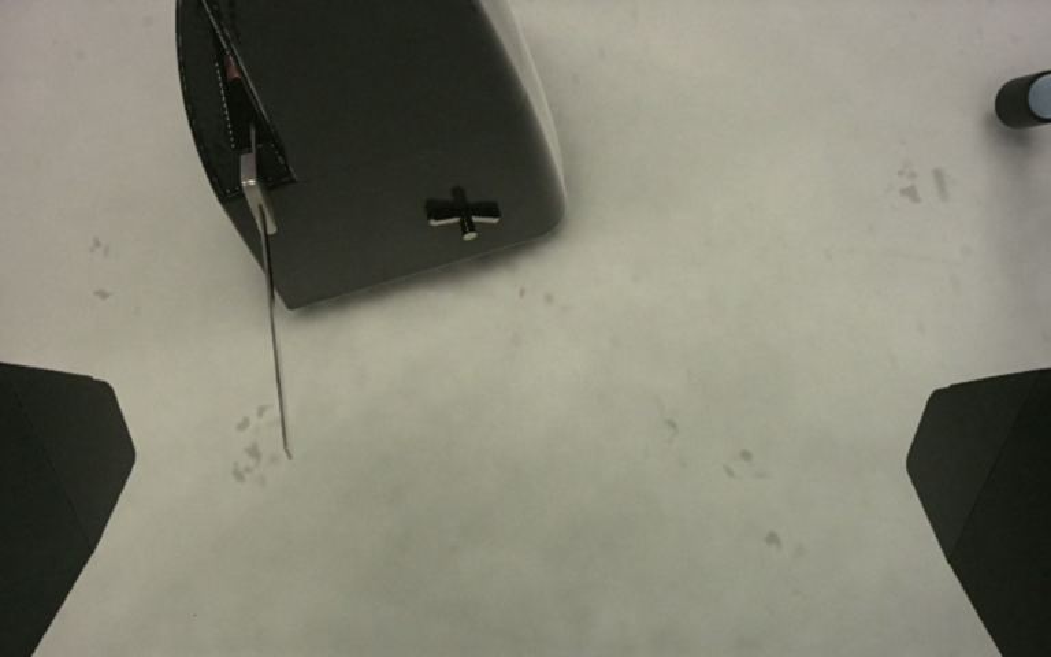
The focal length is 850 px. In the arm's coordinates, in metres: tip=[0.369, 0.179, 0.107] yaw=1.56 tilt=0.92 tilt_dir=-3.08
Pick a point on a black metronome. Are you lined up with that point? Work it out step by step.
Black metronome: pixel (301, 141)
Going straight down, the gripper lands at: (574, 519)
Error right in the picture ≈ -0.062 m
Error up in the picture ≈ 0.084 m
Picture right, in the arm's axes = (cos(yaw), sin(yaw)) = (cos(1.56), sin(1.56)) = (0.011, 1.000)
Picture up, in the arm's axes = (-sin(yaw), cos(yaw)) = (-1.000, 0.011)
Move = error right * picture right + error up * picture up = -0.062 * (0.011, 1.000) + 0.084 * (-1.000, 0.011) = (-0.085, -0.061) m
Target = tip + move = (0.369, 0.179) + (-0.085, -0.061) = (0.284, 0.118) m
Distance to move = sqrt((-0.085)^2 + (-0.061)^2) = 0.105 m
Lined up (within 0.02 m)? 0.105 >= 0.02, so no
